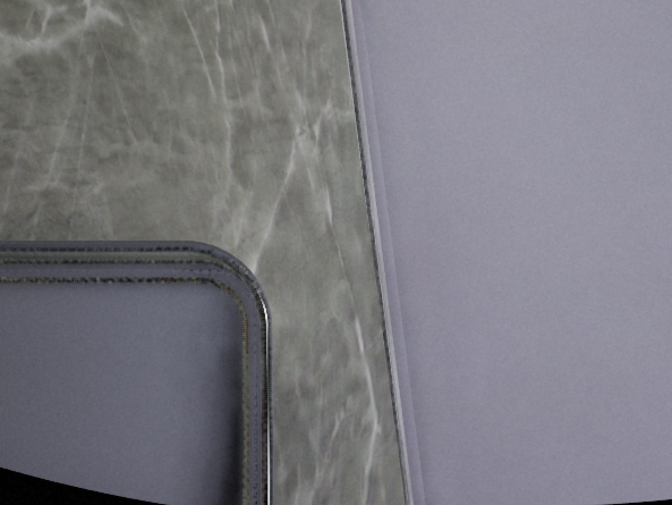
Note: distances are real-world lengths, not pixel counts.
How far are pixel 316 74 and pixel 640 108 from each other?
0.849ft

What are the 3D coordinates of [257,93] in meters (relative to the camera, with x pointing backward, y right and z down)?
(-0.431, -0.055, -0.112)

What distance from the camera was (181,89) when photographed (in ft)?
1.225

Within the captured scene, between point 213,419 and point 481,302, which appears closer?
point 213,419

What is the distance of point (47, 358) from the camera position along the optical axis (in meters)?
0.122

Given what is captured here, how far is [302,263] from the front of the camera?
1.476 feet

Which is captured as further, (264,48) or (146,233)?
(264,48)

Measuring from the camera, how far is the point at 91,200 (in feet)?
1.028

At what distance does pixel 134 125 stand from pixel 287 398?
0.676ft

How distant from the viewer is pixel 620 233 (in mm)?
494

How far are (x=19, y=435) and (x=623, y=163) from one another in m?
0.485

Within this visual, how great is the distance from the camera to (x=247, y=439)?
119 millimetres

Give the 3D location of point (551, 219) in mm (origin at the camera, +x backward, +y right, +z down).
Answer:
(-527, 188, -29)

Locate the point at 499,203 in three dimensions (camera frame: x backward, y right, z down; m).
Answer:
(-0.554, 0.150, -0.045)

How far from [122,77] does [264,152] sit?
11.7 centimetres

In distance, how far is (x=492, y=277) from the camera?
1.848ft

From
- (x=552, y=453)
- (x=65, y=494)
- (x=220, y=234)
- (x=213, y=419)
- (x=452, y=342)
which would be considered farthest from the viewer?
(x=452, y=342)

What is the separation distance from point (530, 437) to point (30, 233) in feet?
1.494

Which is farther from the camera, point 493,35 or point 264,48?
point 493,35

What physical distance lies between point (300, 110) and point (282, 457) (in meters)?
0.258

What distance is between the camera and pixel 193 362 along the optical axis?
0.398 feet

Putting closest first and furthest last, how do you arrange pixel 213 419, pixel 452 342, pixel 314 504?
pixel 213 419
pixel 314 504
pixel 452 342

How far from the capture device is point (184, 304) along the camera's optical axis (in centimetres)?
12.2
